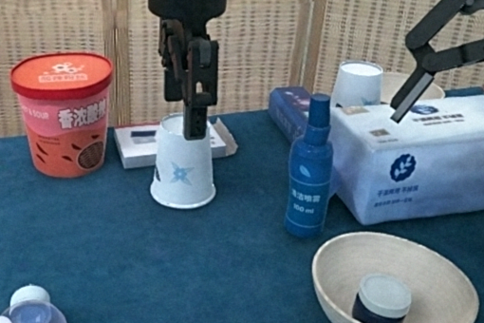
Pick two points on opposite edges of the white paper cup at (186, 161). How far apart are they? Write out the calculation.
True size ≈ 6.1 cm
Opposite edges: (155, 161), (211, 161)
Size in the image = 211 - 155 = 56 px
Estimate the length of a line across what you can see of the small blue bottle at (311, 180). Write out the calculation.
True size ≈ 3.9 cm
Opposite edges: (289, 178), (331, 182)
Size in the image = sqrt((331 - 289)^2 + (182 - 178)^2) = 42 px
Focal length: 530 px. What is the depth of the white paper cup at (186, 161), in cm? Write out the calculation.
Distance from the camera = focal length * true size / size in the image = 530 * 6.1 / 56 = 57.7 cm
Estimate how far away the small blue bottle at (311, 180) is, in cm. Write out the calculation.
Distance from the camera = focal length * true size / size in the image = 530 * 3.9 / 42 = 49.2 cm
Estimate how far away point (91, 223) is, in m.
0.558
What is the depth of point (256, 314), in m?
0.451
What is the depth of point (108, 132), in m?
0.738
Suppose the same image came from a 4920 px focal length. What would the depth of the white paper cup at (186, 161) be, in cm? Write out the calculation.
Distance from the camera = focal length * true size / size in the image = 4920 * 6.1 / 56 = 535.9 cm
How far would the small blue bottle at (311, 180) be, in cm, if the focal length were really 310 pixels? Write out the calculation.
Distance from the camera = focal length * true size / size in the image = 310 * 3.9 / 42 = 28.8 cm
